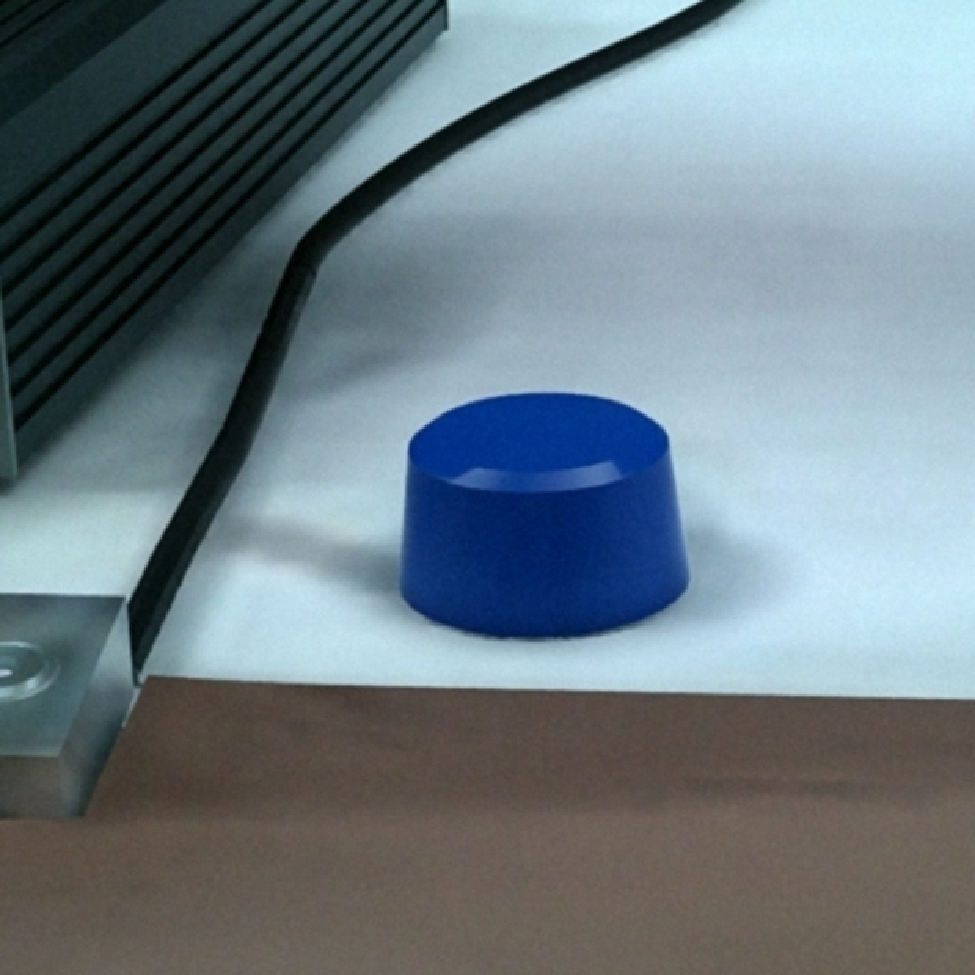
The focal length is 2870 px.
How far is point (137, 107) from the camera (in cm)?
48.0
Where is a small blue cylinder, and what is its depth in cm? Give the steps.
Location: (587, 558)
Edges: (403, 514), (681, 514)
Apparent span = 681 − 403 = 278 px
Physical span ≈ 3.9 cm
Distance from the camera = focal length × physical span / apparent span = 2870 × 3.9 / 278 = 40.3 cm
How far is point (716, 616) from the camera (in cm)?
40.5
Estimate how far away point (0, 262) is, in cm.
43.0
